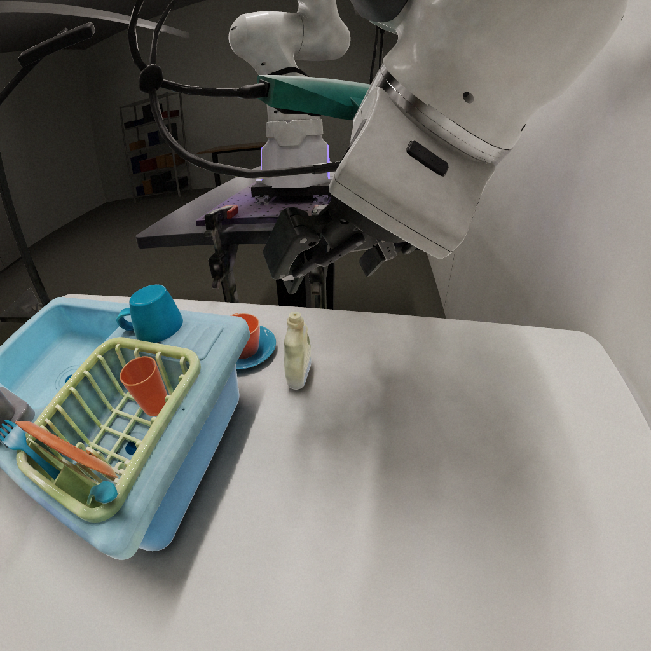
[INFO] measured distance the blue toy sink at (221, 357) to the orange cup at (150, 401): 87 mm
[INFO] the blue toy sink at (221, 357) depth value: 285 mm
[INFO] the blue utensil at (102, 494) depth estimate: 147 mm
